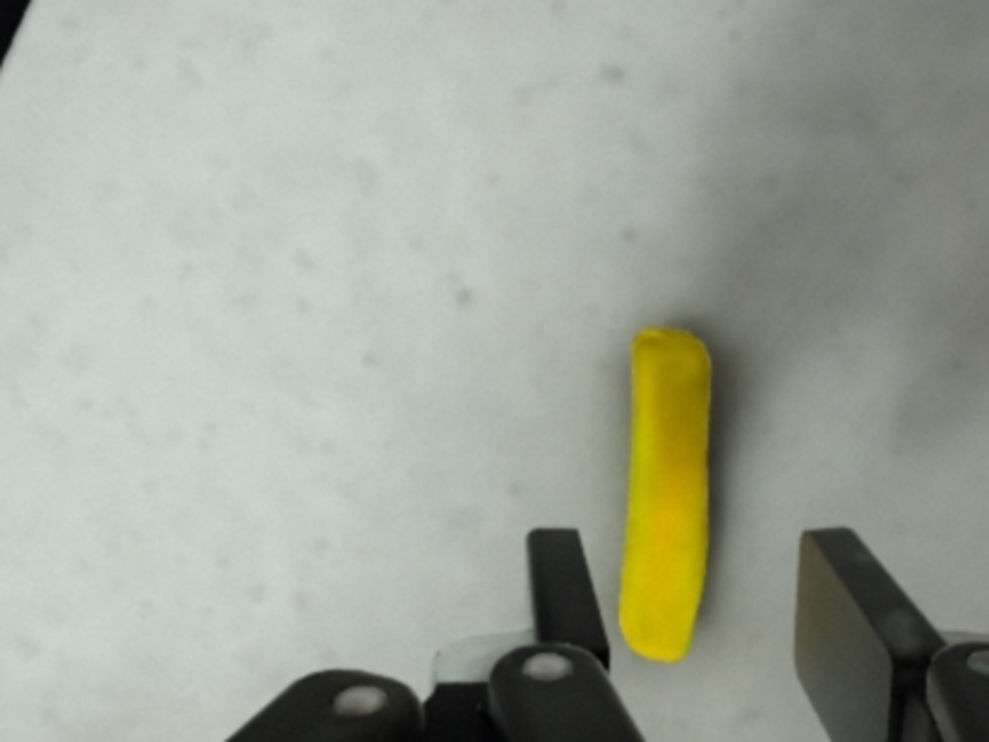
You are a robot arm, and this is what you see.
estimated depth of the yellow toy fry at (x=656, y=498) - 8 inches
the yellow toy fry at (x=656, y=498) end-to-end length - 2 inches
